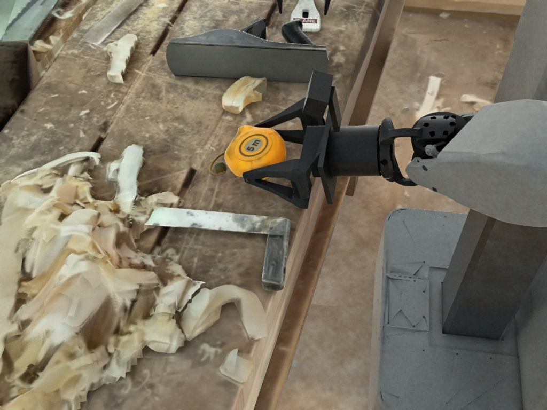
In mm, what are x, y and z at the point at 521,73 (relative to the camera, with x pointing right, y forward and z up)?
(331, 941, 176)

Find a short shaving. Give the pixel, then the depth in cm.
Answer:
(233,370), 70.5 cm

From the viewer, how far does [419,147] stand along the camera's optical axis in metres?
0.74

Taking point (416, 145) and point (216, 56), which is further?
point (216, 56)

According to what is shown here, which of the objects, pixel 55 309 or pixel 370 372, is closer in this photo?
pixel 55 309

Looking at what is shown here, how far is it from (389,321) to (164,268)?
0.77 m

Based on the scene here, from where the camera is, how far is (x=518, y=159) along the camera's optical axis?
2.051 feet

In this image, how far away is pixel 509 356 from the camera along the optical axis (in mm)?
1388

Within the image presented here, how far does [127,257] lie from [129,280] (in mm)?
51

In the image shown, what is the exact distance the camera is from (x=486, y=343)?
140.9cm

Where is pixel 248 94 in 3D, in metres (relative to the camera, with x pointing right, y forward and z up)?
(-0.034, 0.933, 0.147)

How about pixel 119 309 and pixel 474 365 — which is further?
pixel 474 365

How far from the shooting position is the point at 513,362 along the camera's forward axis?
1.38m

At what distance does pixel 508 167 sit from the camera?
634mm

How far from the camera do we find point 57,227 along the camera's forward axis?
2.516 ft

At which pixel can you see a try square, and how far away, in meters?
(278,244), 0.788 meters

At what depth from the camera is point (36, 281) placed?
2.475ft

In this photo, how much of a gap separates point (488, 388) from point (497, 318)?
0.14 m

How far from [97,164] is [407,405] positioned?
78.3 centimetres
